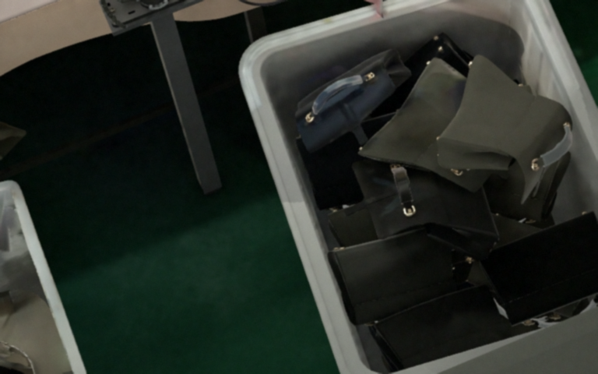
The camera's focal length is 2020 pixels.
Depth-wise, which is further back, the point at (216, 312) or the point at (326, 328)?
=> The more distant is the point at (216, 312).
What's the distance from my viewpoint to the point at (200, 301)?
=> It's about 14.8 feet away.
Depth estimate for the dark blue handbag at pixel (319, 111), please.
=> The depth is 13.4 feet.
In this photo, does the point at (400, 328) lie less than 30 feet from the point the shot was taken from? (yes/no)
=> Yes.
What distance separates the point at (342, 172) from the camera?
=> It's about 13.5 feet away.
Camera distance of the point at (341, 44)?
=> 13.6 feet.
